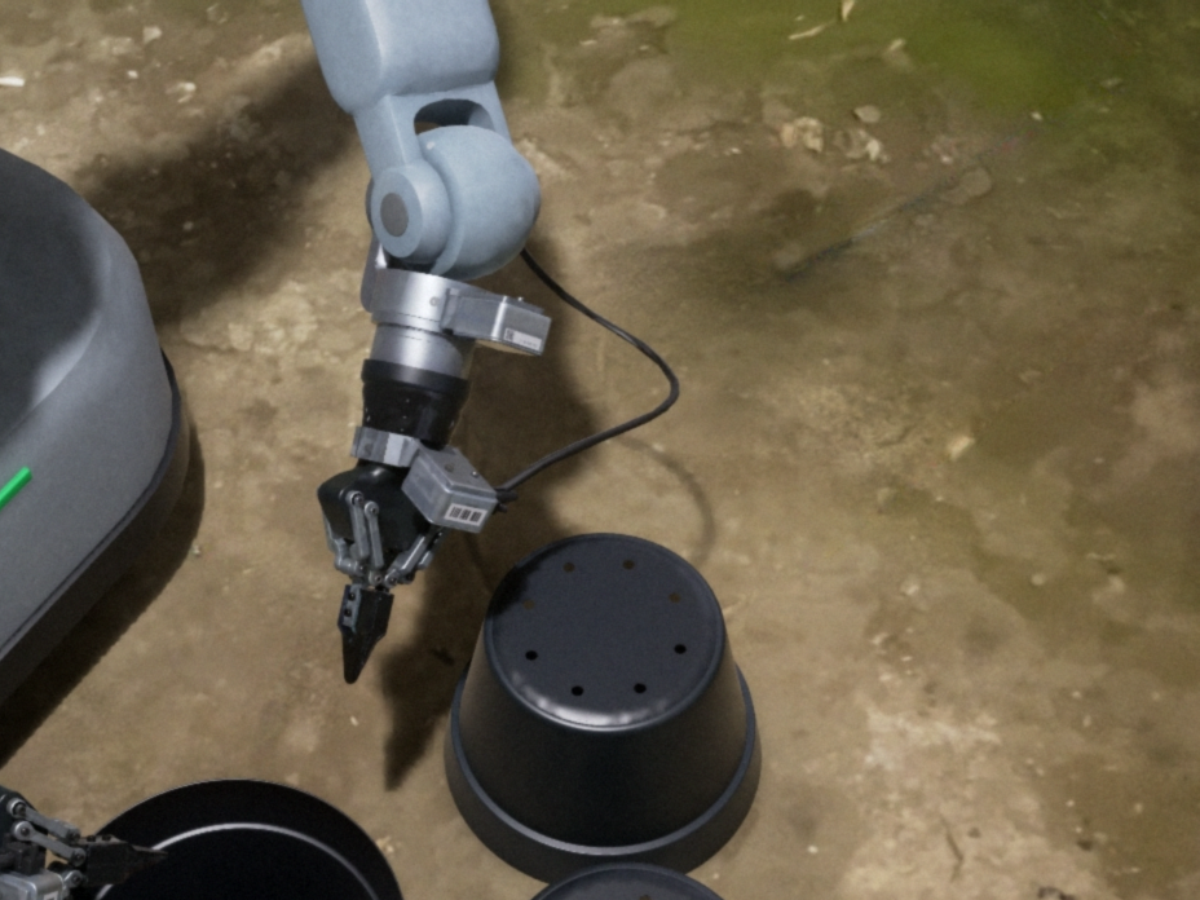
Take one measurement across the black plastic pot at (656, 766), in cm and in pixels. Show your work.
Real span ≈ 20.6 cm
Opposite edges: (448, 717), (750, 694)
Apparent span = √((750 - 448)² + (717 - 694)²) = 303 px
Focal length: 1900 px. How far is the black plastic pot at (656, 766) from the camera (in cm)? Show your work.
Depth = focal length × real span / apparent span = 1900 × 20.6 / 303 = 129.2 cm
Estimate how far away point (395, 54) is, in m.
1.122
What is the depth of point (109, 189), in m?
1.692
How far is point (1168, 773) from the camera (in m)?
1.292
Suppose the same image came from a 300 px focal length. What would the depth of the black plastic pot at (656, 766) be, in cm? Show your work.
Depth = focal length × real span / apparent span = 300 × 20.6 / 303 = 20.4 cm
